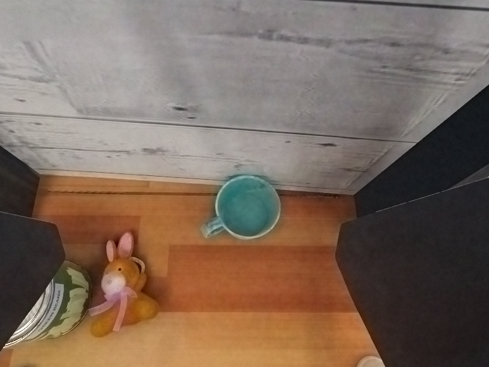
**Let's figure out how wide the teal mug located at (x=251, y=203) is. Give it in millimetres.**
~59mm.

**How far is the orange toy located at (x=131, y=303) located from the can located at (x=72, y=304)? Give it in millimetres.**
~45mm.

